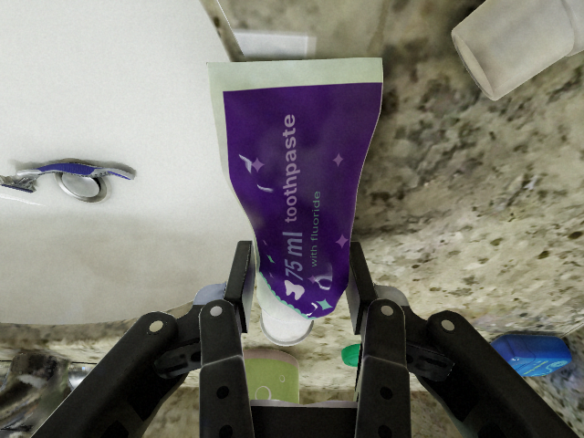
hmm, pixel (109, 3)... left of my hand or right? Left.
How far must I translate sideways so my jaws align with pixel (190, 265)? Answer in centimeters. Left by 10 centimetres.
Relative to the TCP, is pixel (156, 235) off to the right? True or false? False.
